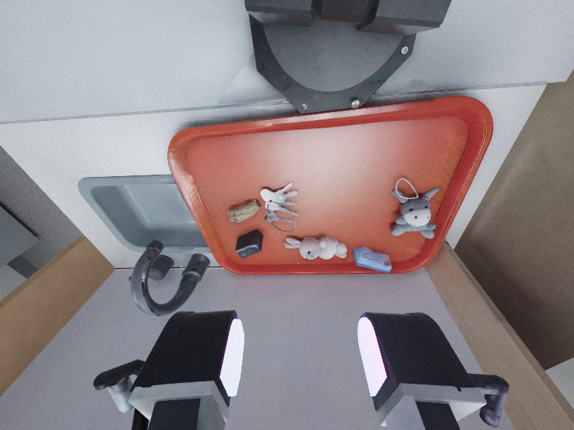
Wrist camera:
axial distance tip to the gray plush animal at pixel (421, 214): 17.4 cm
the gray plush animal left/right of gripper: Right
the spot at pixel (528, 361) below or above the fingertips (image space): Below
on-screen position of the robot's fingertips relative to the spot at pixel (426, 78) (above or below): Below
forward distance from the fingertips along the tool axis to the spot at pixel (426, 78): 20.8 cm
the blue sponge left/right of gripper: Right
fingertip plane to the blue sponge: 20.2 cm
